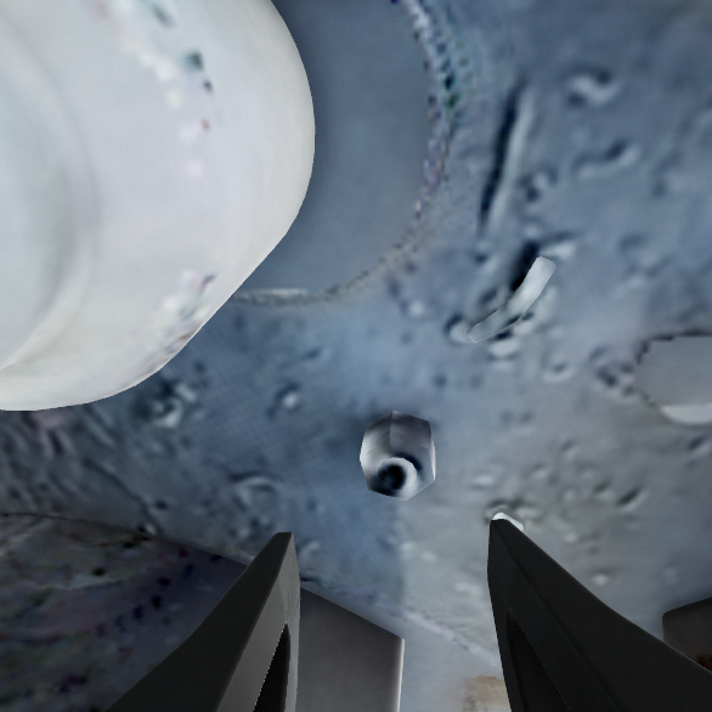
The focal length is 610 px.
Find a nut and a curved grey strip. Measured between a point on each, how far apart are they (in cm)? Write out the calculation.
Nut: pixel (399, 463), depth ≈ 14.0 cm
Curved grey strip: pixel (529, 287), depth ≈ 12.0 cm
Gap across the image ≈ 4.5 cm
Depth gap = 14.0 - 12.0 = 2.0 cm
Straight-line distance = √(gap across the image² + depth gap²) = √(4.5² + 2.0²) = 4.9 cm
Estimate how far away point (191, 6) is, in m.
0.066
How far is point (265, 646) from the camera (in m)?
0.079
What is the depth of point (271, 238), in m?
0.100
